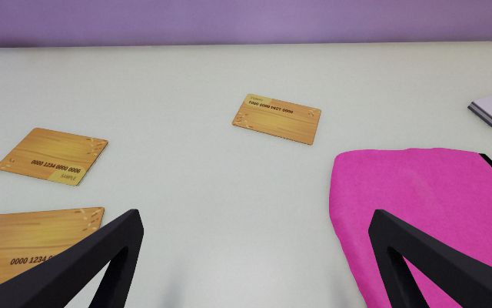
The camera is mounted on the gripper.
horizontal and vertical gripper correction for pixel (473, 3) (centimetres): right 28.4, then up 7.5
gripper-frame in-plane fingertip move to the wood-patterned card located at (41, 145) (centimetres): left 20.7, then down 4.5
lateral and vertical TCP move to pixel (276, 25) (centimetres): right 3.7, then up 4.8
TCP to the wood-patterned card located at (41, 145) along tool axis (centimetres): 14.3
